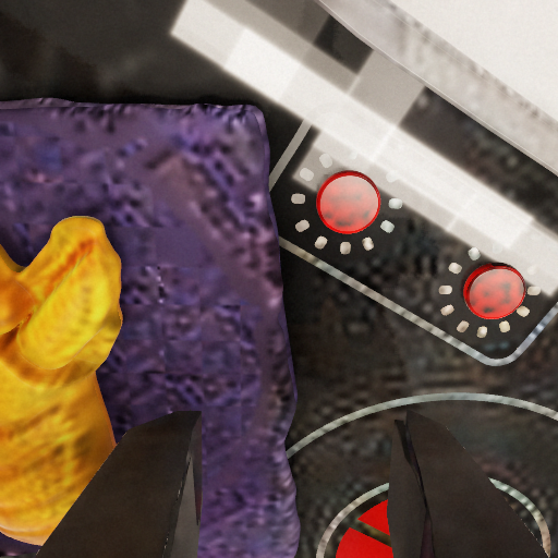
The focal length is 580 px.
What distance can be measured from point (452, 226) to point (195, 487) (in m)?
0.069

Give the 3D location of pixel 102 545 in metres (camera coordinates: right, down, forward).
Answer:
(-0.022, 0.033, 0.071)

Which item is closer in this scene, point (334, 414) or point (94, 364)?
point (94, 364)

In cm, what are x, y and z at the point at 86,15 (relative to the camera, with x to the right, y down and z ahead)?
(-3.3, -4.6, 10.0)

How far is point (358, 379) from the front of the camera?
0.428ft

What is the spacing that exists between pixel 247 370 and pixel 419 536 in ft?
0.158

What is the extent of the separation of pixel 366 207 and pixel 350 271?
0.049 feet

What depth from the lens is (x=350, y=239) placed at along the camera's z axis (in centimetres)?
11.7

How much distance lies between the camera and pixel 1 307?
0.320 feet

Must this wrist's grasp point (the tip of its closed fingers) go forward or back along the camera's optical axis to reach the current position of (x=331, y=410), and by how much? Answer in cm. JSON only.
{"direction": "forward", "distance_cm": 2.9}

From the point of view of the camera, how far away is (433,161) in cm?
11.1

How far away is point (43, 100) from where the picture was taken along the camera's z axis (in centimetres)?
10.2

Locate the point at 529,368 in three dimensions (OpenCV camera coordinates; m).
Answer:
(0.056, 0.020, 0.129)

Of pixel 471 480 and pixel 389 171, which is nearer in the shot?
pixel 471 480

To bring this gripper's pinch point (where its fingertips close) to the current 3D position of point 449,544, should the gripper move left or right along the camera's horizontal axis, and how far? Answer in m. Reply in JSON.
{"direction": "right", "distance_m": 0.018}

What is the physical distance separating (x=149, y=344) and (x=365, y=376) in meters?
0.048

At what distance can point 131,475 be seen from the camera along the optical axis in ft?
0.271

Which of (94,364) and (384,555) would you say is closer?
(94,364)

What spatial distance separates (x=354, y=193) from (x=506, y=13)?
0.041m

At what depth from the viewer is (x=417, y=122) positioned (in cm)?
10.8

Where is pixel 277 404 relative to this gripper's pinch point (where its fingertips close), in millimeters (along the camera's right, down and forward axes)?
(-3, -7, 16)

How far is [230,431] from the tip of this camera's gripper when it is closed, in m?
0.022

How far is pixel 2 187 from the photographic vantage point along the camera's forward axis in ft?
0.335

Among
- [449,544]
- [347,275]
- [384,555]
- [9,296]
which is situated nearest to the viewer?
[449,544]

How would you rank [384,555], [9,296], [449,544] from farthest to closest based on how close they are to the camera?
[384,555], [9,296], [449,544]

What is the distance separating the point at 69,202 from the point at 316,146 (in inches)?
1.82

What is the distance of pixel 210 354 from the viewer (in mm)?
115
